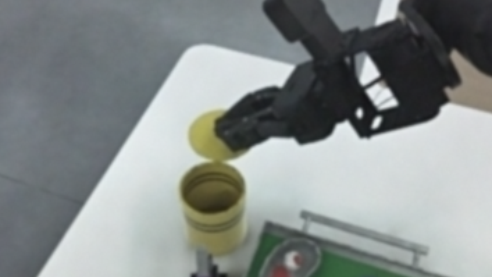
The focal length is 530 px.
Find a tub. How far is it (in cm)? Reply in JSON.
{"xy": [211, 196], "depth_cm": 73.8}
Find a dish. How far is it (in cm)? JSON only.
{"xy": [273, 266], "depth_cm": 62.4}
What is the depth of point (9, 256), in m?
1.58
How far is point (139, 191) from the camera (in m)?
0.77
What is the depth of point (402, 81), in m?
0.48
